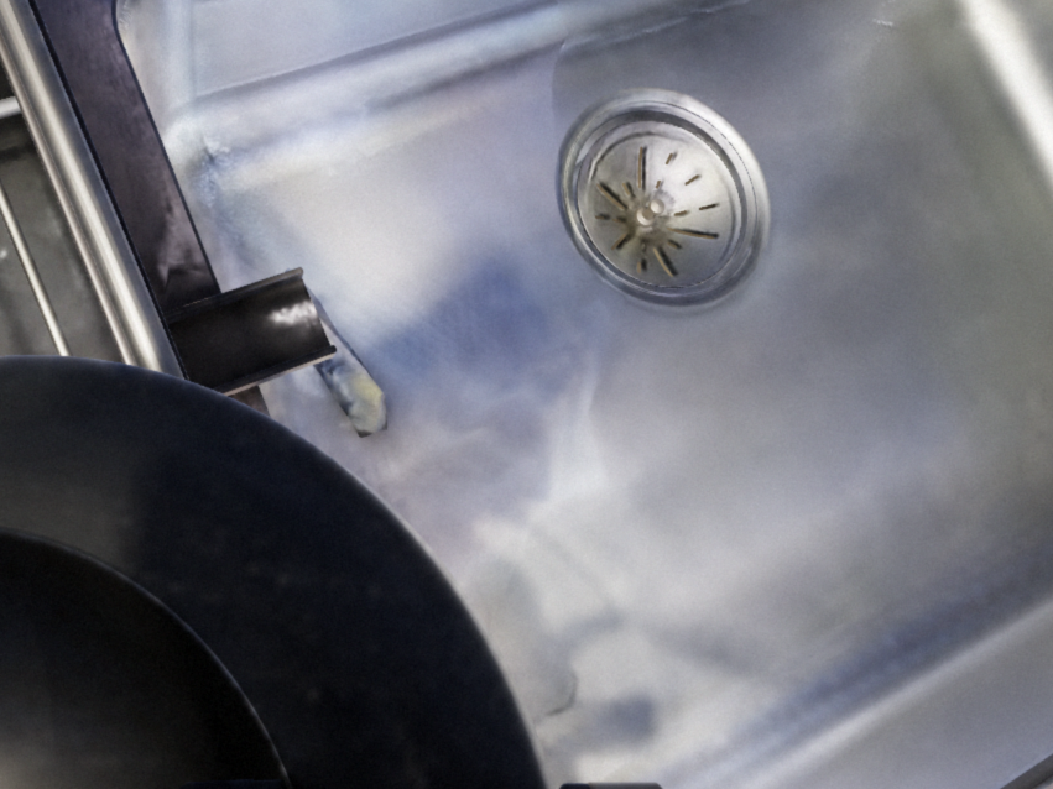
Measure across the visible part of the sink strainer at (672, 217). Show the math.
True size: about 9.7 cm
Edge pixels: (595, 141), (722, 267)
Size in pixels = sqrt((722 - 595)^2 + (267 - 141)^2) = 179 px
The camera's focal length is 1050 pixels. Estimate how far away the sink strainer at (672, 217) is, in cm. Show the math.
Distance = focal length * true size / size in pixels = 1050 * 9.7 / 179 = 56.9 cm
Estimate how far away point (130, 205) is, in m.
0.336
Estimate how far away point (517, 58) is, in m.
0.542
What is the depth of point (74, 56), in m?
0.342
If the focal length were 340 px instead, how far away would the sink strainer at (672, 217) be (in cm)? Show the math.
Distance = focal length * true size / size in pixels = 340 * 9.7 / 179 = 18.4 cm
